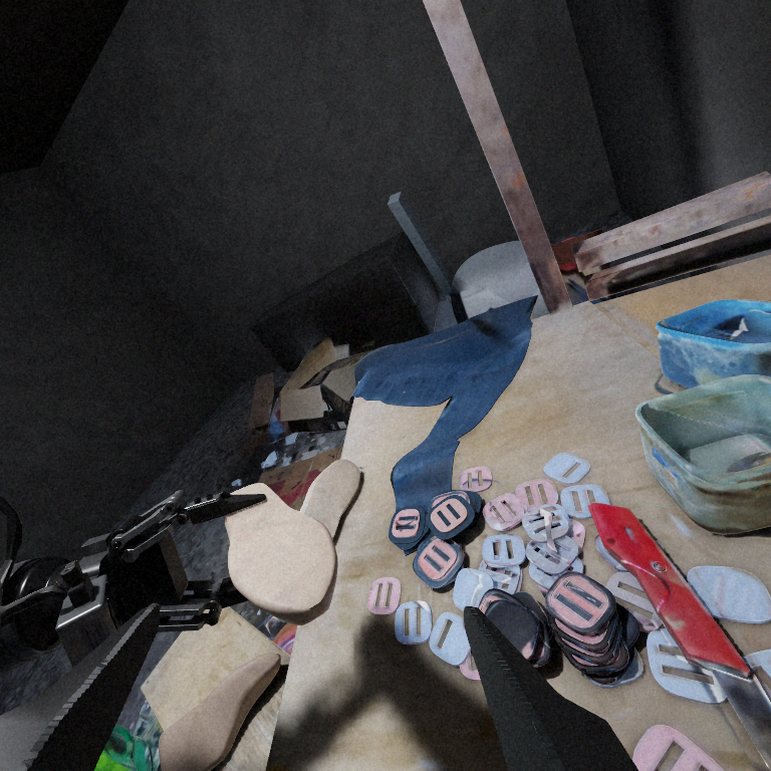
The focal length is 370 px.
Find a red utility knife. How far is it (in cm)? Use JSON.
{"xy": [752, 703], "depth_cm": 22.9}
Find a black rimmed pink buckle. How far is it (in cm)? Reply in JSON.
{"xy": [594, 645], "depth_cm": 27.7}
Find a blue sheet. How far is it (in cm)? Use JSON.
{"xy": [388, 375], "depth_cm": 87.3}
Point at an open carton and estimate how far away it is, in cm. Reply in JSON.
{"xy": [330, 392], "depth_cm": 188.8}
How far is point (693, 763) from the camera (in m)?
0.227
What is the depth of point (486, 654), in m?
0.084
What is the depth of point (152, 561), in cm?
29.1
